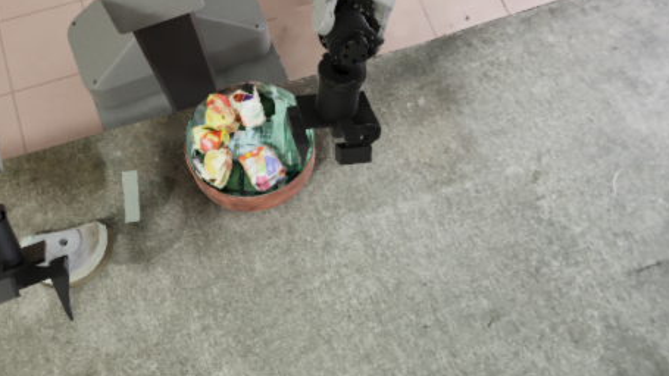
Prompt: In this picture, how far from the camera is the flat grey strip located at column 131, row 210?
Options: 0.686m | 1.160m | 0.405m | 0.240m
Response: 1.160m

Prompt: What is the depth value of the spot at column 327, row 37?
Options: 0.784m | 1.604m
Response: 0.784m

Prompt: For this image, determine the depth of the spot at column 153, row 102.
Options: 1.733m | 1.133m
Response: 1.733m

